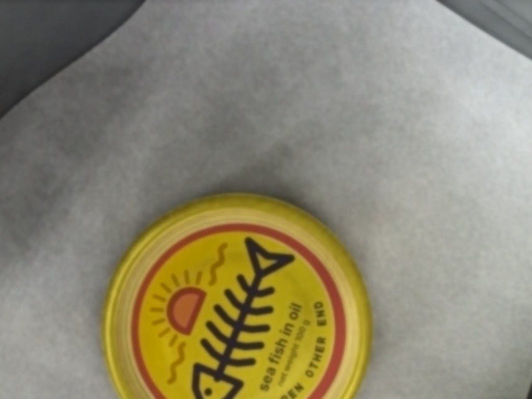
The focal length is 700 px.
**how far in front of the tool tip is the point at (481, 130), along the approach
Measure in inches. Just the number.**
4.2

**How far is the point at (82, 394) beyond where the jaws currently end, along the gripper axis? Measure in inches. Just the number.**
2.2

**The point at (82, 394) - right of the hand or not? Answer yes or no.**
no

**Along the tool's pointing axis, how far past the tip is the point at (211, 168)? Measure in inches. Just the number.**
3.9

